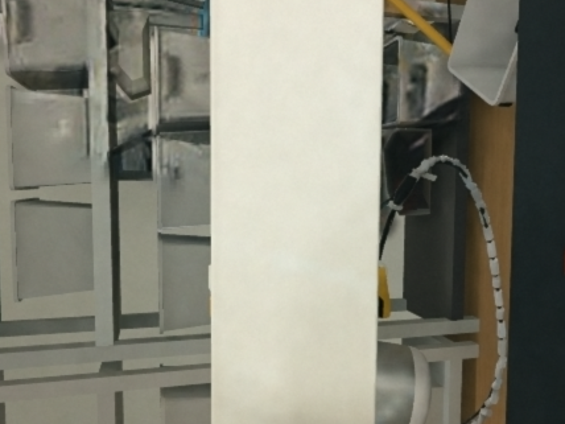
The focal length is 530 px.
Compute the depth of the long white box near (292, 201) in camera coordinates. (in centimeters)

18.7 cm.

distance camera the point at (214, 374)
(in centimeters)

19.1 cm.

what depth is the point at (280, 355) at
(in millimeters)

190 mm.

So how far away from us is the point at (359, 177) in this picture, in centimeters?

18.6 cm.

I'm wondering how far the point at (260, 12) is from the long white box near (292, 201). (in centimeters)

6.6 cm.

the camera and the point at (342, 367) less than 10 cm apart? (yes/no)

No.

